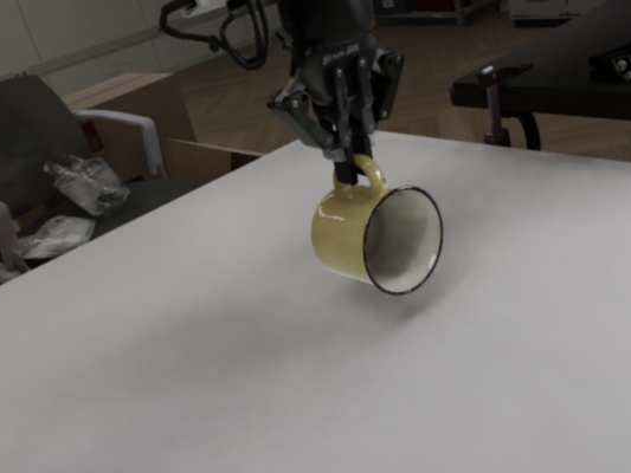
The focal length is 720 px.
From the crumpled bag at (83,189) to the cup at (394,248) it is 143 cm.
The depth of the cup at (394,248) is 69 cm.
Relative to the camera, the crumpled bag at (83,189) sits at a depth of 193 cm.
